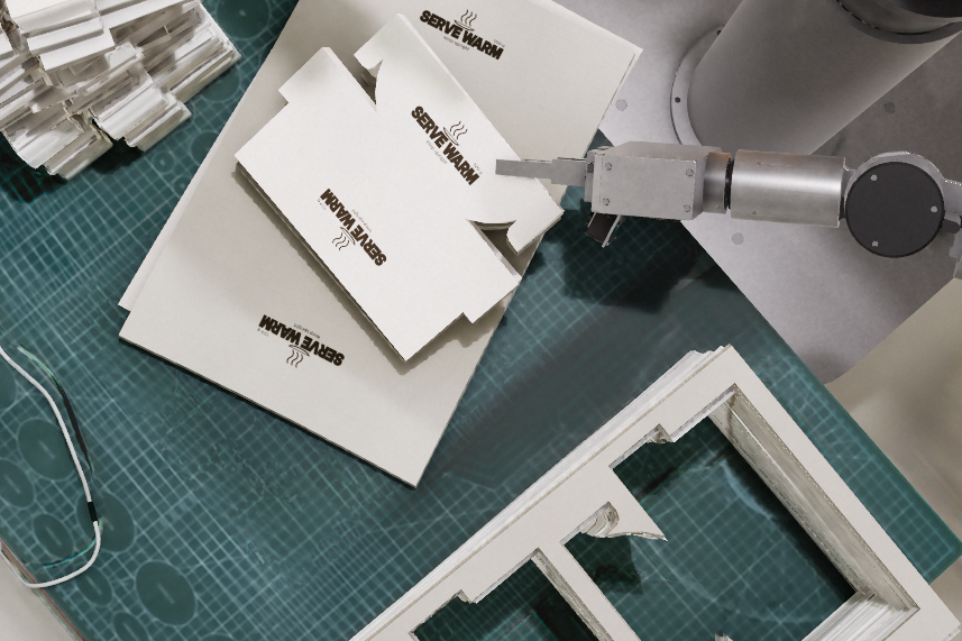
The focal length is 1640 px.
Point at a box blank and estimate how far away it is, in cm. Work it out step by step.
Pixel: (401, 227)
Edges: (303, 66), (498, 300)
Apparent size = sqrt((498 - 303)^2 + (300 - 66)^2) = 305 px
Physical size ≈ 24.1 cm
Distance = focal length * physical size / apparent size = 1640 * 24.1 / 305 = 129.6 cm
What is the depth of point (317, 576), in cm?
134.6
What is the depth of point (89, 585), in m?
1.337
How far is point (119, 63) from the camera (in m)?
1.180
